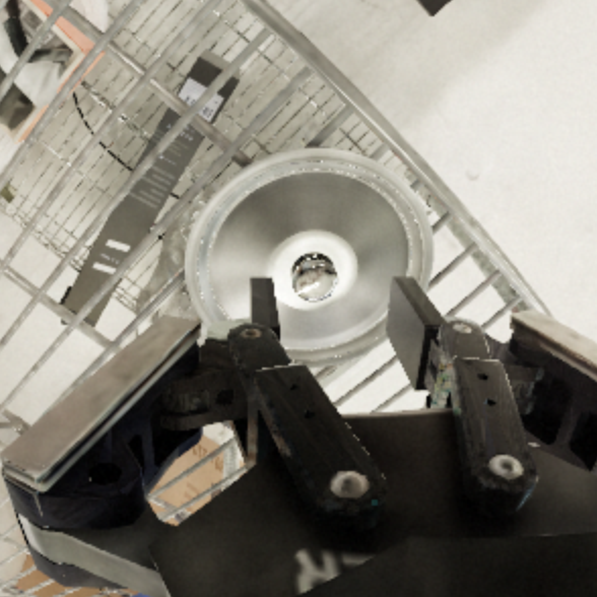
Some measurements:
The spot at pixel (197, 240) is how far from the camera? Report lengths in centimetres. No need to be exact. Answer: Around 19 cm
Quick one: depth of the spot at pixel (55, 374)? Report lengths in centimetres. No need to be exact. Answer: Around 114 cm
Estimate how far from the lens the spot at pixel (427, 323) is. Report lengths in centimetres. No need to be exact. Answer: Around 14 cm
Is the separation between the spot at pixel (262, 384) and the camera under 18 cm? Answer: Yes
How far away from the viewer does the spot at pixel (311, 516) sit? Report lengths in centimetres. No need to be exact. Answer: Around 7 cm
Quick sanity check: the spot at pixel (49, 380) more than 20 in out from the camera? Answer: Yes
